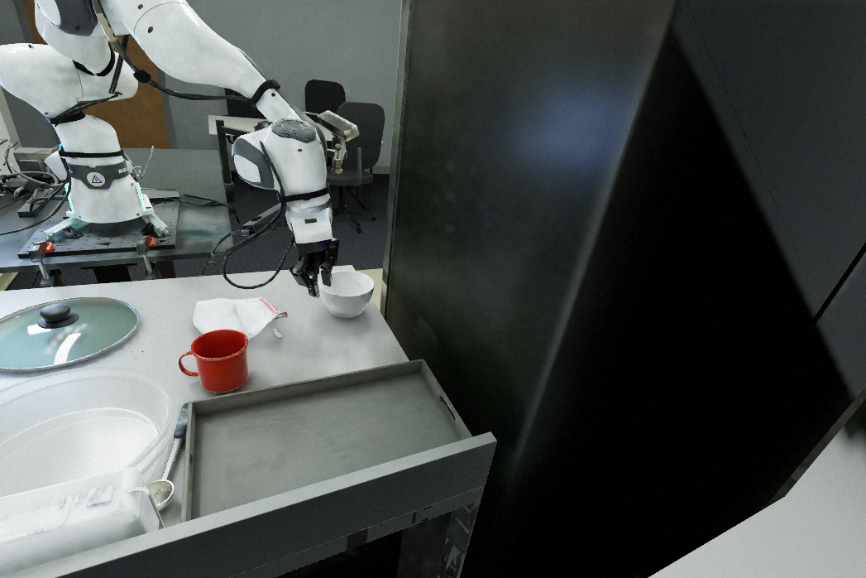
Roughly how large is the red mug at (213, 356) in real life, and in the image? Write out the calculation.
Actual span ≈ 11.0 cm
Edge pixels: (213, 330), (213, 391)
Span in pixels = 391 - 330 = 61 px
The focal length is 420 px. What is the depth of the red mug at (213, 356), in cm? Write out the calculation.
Distance from the camera = focal length · actual span / span in pixels = 420 · 11.0 / 61 = 75.7 cm
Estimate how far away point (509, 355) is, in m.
0.677
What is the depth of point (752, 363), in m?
0.900
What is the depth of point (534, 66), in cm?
55.1
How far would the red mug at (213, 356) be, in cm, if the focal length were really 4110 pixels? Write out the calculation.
Distance from the camera = focal length · actual span / span in pixels = 4110 · 11.0 / 61 = 741.1 cm
